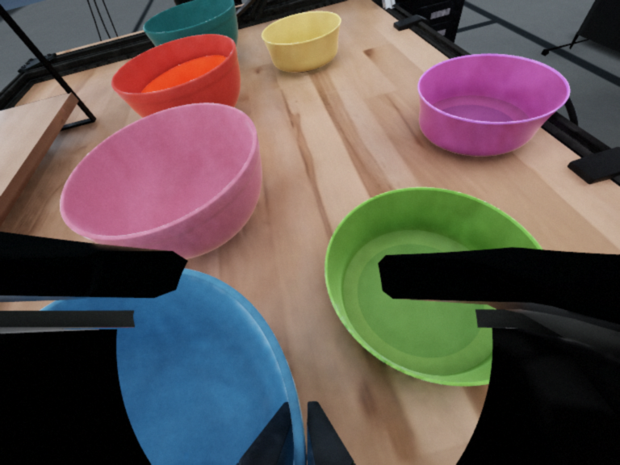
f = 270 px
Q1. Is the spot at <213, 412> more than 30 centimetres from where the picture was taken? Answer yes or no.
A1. No

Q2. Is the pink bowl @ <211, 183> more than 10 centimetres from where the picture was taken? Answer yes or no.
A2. Yes

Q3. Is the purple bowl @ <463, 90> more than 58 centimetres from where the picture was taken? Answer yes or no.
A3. No

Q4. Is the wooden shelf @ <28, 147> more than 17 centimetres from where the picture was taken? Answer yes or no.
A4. Yes

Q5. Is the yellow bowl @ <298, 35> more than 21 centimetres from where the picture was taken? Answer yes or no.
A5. Yes

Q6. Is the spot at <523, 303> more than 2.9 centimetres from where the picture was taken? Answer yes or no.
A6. No

